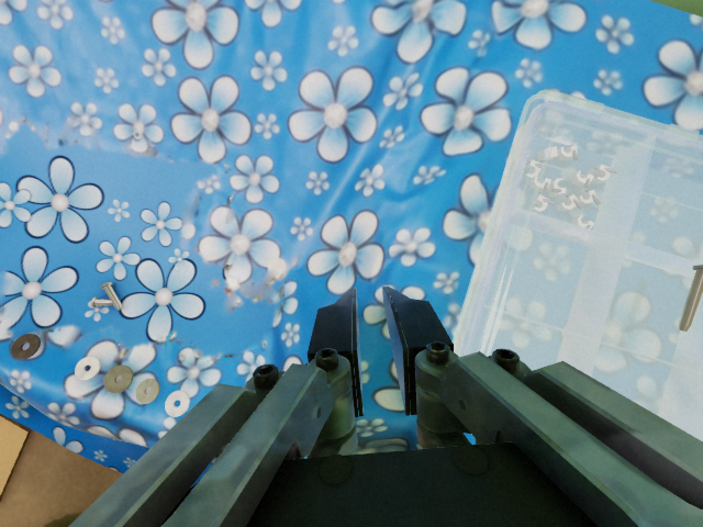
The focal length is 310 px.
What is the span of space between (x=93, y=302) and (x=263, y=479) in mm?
275

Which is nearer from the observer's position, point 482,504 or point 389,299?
point 482,504

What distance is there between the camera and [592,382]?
0.048 m

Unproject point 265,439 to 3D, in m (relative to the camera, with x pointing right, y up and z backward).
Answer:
(-0.012, -0.024, -0.043)

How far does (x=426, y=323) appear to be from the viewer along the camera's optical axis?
0.087 meters

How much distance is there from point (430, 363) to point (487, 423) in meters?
0.018

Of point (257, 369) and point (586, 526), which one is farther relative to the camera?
point (257, 369)

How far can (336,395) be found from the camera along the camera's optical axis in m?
0.066

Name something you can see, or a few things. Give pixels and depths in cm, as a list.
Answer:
- off-white washer (181, 394): 22.7 cm
- grey washer (152, 394): 22.8 cm
- pinkish-grey washer (17, 352): 23.2 cm
- metal fastener (698, 284): 16.1 cm

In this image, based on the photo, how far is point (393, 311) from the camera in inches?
3.78

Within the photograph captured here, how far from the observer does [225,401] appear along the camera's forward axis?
0.051m

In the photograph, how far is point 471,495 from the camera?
0.130 feet

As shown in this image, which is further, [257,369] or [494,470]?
[257,369]

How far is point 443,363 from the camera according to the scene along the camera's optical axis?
66 millimetres

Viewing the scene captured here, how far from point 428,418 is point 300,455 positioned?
32mm

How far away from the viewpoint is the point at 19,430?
0.456 meters

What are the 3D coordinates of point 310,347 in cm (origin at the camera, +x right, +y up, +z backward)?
(-1.1, -2.2, -8.0)
